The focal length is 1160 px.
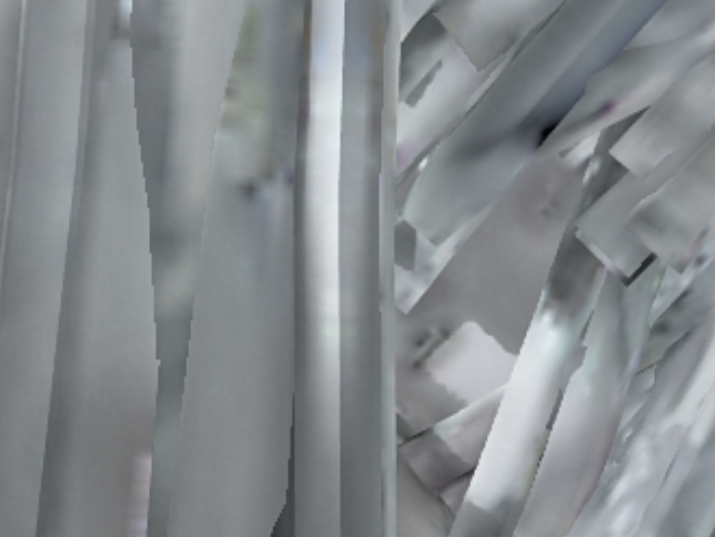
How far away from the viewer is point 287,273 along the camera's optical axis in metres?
0.148

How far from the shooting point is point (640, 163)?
334mm

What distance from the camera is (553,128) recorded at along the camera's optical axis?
13.30 inches

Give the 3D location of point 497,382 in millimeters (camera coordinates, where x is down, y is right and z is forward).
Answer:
(42, 52, 426)

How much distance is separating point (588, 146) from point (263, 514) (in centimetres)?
27.7

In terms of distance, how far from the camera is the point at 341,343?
144 millimetres

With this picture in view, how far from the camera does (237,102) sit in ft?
0.472

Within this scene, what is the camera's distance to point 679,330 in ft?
1.213

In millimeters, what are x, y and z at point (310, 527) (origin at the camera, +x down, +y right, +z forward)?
(32, -6, 147)

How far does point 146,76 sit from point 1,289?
33 millimetres

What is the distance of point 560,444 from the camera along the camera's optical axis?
0.376m

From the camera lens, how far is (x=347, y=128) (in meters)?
0.144

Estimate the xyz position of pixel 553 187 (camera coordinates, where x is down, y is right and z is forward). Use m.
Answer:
(-0.029, 0.069, 0.401)

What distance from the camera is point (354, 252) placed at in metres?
0.146
